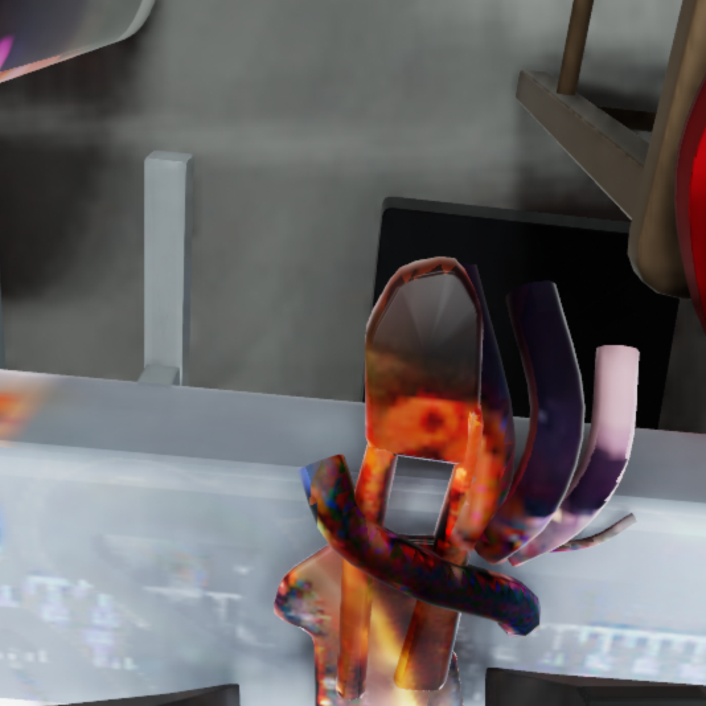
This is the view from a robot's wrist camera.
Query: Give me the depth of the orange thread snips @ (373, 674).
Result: 18.2 centimetres from the camera.
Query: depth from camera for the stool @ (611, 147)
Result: Somewhere near 51.0 centimetres.
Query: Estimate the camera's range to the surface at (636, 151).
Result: Somewhere near 49.2 centimetres.
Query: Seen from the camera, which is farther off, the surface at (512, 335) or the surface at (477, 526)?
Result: That would be the surface at (512, 335).
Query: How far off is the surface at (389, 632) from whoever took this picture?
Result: The depth is 17.7 centimetres.
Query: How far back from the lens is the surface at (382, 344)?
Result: It's roughly 15.1 centimetres from the lens.
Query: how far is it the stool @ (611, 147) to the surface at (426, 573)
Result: approx 40.4 centimetres
